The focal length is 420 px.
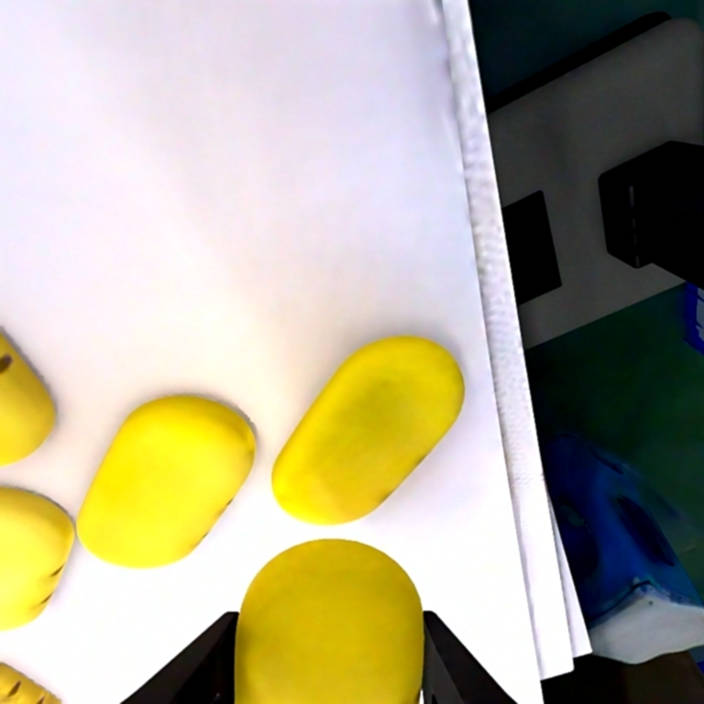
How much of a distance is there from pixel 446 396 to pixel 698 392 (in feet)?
5.175

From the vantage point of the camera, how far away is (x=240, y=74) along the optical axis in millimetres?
84

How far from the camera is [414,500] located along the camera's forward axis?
0.535ft

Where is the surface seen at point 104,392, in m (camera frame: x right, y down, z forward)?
(-0.071, 0.012, 0.121)

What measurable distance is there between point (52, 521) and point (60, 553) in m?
0.015

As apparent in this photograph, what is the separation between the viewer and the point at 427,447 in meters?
0.133

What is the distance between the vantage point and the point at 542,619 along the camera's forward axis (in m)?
0.259

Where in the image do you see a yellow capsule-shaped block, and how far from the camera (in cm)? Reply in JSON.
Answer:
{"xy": [398, 381], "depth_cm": 11.7}

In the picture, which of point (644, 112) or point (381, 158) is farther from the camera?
point (644, 112)

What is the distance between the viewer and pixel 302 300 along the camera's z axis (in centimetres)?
11.2

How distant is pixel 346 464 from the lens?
5.17 inches

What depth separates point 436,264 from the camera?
0.111 m

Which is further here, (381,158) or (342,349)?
(342,349)

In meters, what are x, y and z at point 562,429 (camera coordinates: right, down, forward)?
(0.662, 0.244, 1.331)

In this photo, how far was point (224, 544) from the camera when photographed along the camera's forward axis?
165 millimetres

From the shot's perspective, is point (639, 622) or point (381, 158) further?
point (639, 622)

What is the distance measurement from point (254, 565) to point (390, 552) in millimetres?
57

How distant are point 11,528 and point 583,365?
1.308 m
